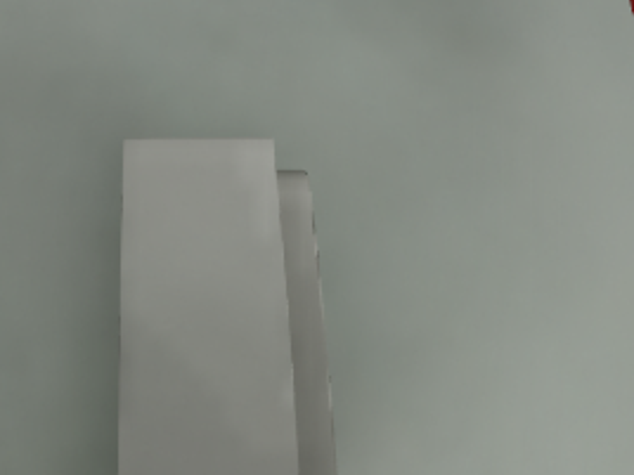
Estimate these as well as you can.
Need to know how much deeper the spot at pixel 169,121 is than the spot at pixel 150,296. Roughly is fine.
=> ~9 centimeters.
In this picture, how far from the camera is the spot at pixel 412,152? Roughly is fine.
=> ~18 centimeters.
The white toy brick located at 214,369 and the spot at pixel 545,452: which is further from the camera?
=> The spot at pixel 545,452.
